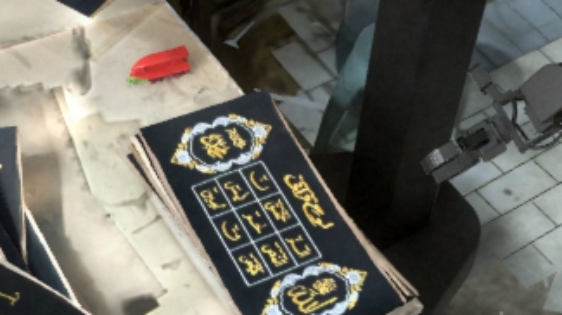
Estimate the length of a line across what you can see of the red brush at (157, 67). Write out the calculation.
Real size ≈ 11.5 cm
Endpoints: (129, 75), (186, 60)
Size in the image = √((186 - 129)² + (75 - 60)²) = 59 px
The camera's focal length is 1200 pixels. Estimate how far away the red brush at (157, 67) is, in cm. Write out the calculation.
Distance = focal length × real size / size in the image = 1200 × 11.5 / 59 = 233.9 cm
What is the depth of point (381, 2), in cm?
237.1
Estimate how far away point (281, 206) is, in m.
2.158
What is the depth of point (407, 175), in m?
2.640
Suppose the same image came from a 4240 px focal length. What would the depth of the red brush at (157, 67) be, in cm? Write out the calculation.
Distance = focal length × real size / size in the image = 4240 × 11.5 / 59 = 826.4 cm
